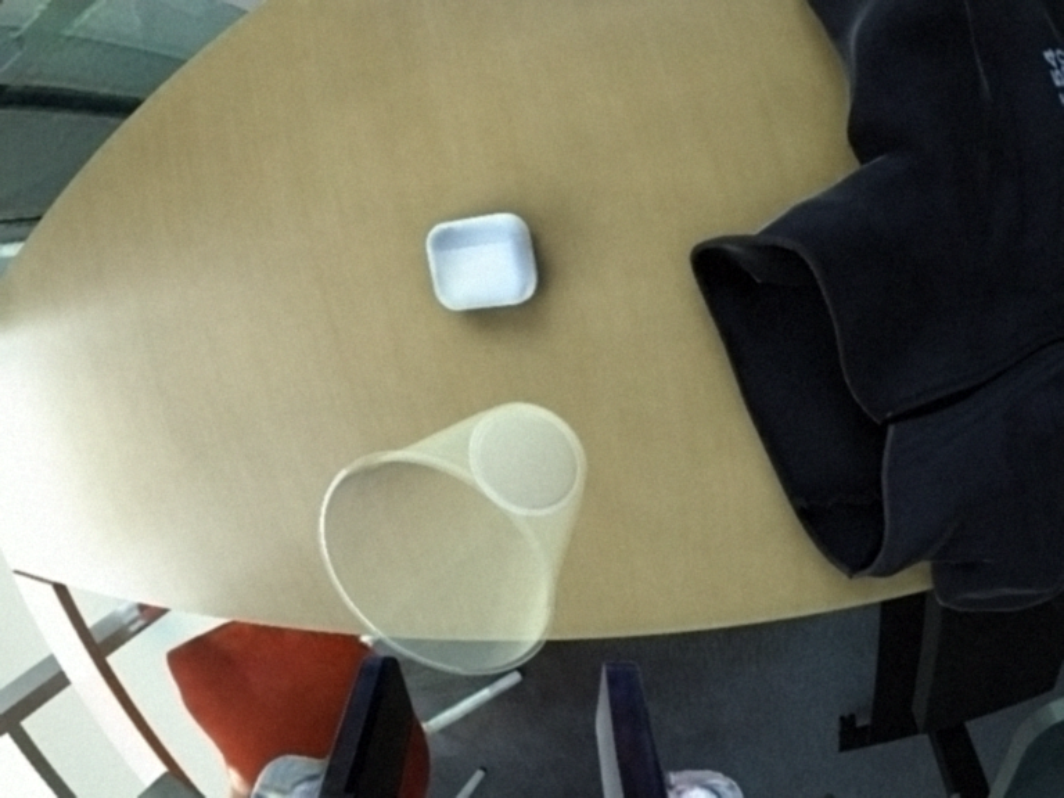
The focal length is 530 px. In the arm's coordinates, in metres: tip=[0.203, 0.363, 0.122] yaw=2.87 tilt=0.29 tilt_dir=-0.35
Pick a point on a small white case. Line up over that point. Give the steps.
Small white case: at (481, 269)
Spot straight below the gripper: (618, 426)
Gap right in the image ≈ -0.063 m
Gap up in the image ≈ 0.077 m
Image right, in the arm's axes = (cos(yaw), sin(yaw)) = (cos(2.87), sin(2.87)) = (-0.963, 0.268)
Image up, in the arm's axes = (-sin(yaw), cos(yaw)) = (-0.268, -0.963)
Move = gap right * image right + gap up * image up = -0.063 * (-0.963, 0.268) + 0.077 * (-0.268, -0.963) = (0.040, -0.091) m
Goal = tip + move = (0.203, 0.363) + (0.040, -0.091) = (0.243, 0.272) m
Distance to move = sqrt(0.040^2 + (-0.091)^2) = 0.099 m
Lined up already (within 0.02 m)? 0.099 >= 0.02, so no
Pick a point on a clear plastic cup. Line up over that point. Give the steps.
Clear plastic cup: at (449, 547)
Spot straight below the gripper: (618, 426)
Gap right in the image ≈ -0.071 m
Gap up in the image ≈ -0.054 m
Image right, in the arm's axes = (cos(yaw), sin(yaw)) = (cos(2.87), sin(2.87)) = (-0.963, 0.268)
Image up, in the arm's axes = (-sin(yaw), cos(yaw)) = (-0.268, -0.963)
Move = gap right * image right + gap up * image up = -0.071 * (-0.963, 0.268) + (-0.054) * (-0.268, -0.963) = (0.083, 0.033) m
Goal = tip + move = (0.203, 0.363) + (0.083, 0.033) = (0.286, 0.396) m
Distance to move = sqrt(0.083^2 + 0.033^2) = 0.089 m
Lined up already (within 0.02 m)? 0.089 >= 0.02, so no
